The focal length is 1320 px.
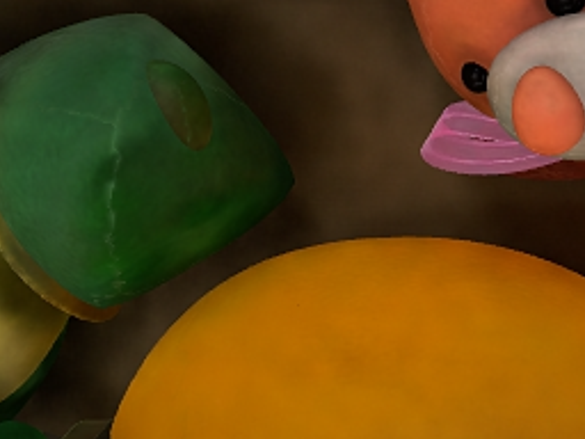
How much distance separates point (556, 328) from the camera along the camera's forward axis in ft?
0.406

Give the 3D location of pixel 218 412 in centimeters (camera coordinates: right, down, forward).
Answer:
(-0.7, 1.8, 12.2)

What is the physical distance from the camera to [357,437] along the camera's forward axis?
114mm

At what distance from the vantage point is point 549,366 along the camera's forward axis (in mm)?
119

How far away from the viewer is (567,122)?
0.386 feet

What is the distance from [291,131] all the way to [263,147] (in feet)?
0.062

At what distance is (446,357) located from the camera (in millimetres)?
118

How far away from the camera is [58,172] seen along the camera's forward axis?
5.06 inches

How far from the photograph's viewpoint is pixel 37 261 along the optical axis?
0.139 metres

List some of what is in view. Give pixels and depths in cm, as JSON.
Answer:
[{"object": "green yellow plush toy", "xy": [17, 248], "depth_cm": 13.9}, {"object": "orange fruit", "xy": [302, 437], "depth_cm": 11.6}]

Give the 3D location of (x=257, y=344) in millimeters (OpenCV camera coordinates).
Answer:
(-3, 12, 126)

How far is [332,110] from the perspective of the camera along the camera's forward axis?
0.520 feet
